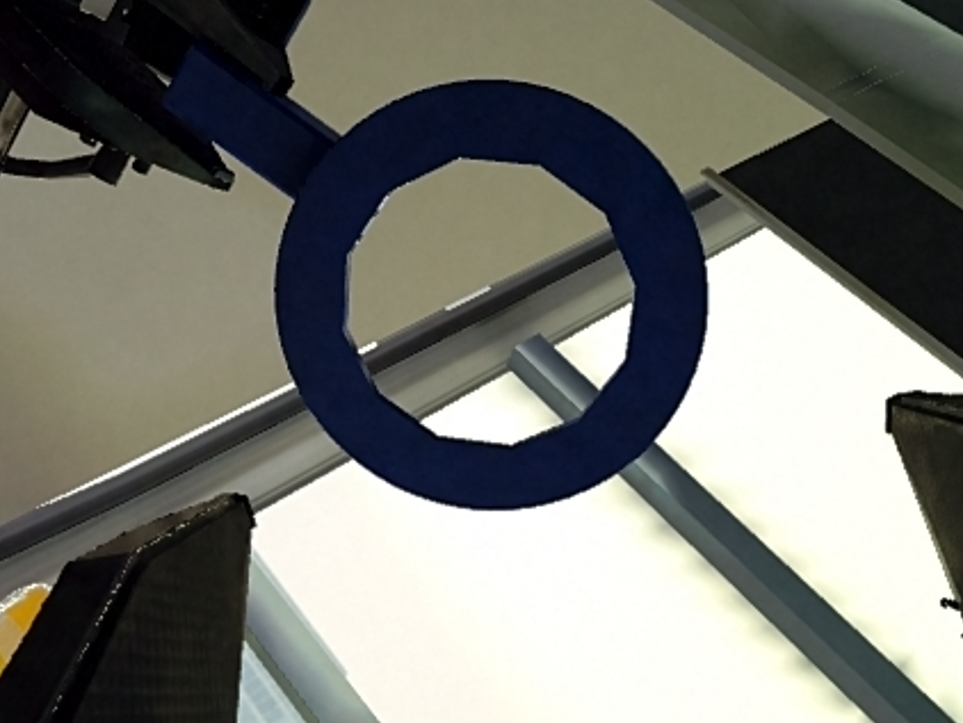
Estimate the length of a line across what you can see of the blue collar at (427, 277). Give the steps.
Real size ~ 6.7 cm
Edge pixels: (402, 492), (450, 82)
Size in the image = sqrt((450 - 402)**2 + (492 - 82)**2) = 413 px
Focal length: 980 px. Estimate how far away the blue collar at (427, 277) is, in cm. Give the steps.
Depth = focal length * real size / size in the image = 980 * 6.7 / 413 = 15.9 cm
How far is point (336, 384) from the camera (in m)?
0.164
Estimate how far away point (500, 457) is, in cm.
16.4
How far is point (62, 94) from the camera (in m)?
0.167
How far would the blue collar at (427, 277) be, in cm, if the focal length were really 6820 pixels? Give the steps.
Depth = focal length * real size / size in the image = 6820 * 6.7 / 413 = 110.6 cm
